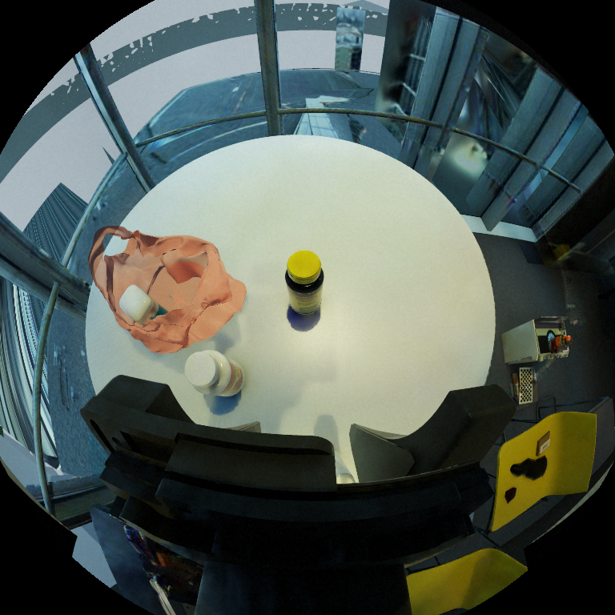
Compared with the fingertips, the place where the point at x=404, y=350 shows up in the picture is higher.
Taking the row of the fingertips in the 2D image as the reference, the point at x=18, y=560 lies below it.
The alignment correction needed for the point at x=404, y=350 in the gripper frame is 6 in right and 2 in down.
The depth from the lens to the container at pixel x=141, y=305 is 10 in.
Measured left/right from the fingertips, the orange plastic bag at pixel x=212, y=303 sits 4 in left.
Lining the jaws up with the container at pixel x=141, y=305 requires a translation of 9 in left and 1 in up.
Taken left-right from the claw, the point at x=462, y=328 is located 11 in right.
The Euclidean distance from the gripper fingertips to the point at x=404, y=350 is 10 in.
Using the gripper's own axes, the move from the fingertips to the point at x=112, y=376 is 14 in left, 4 in down and 6 in forward.
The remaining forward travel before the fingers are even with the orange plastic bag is 5 in.
